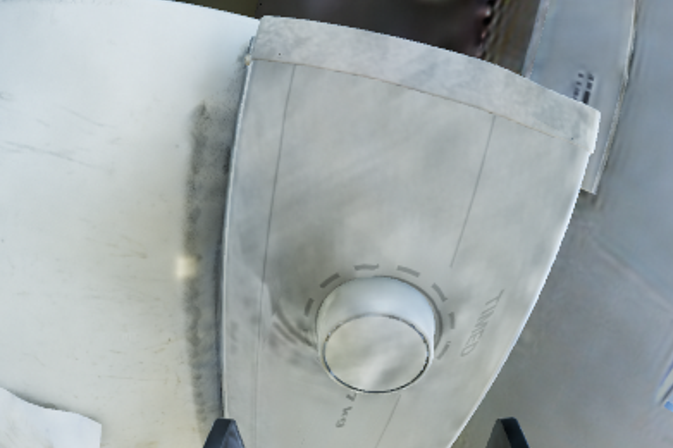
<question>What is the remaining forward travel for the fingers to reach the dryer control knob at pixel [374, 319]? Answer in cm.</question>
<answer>4.0 centimetres</answer>
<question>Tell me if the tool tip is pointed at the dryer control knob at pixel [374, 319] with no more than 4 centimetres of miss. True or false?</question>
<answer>True</answer>
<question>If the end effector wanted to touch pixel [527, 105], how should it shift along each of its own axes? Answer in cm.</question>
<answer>Right by 7.2 centimetres; up by 10.9 centimetres; forward by 5.7 centimetres</answer>
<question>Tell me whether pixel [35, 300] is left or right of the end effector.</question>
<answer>Left</answer>
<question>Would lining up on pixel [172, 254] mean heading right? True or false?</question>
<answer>False</answer>
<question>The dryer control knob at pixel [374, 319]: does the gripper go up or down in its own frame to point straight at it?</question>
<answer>Up</answer>
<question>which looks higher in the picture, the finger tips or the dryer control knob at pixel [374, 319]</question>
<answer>The dryer control knob at pixel [374, 319]</answer>
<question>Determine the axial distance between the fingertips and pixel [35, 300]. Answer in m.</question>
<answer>0.034 metres</answer>
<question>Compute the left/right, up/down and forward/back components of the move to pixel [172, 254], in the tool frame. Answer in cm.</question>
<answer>Left by 12.6 centimetres; up by 2.1 centimetres; forward by 9.9 centimetres</answer>
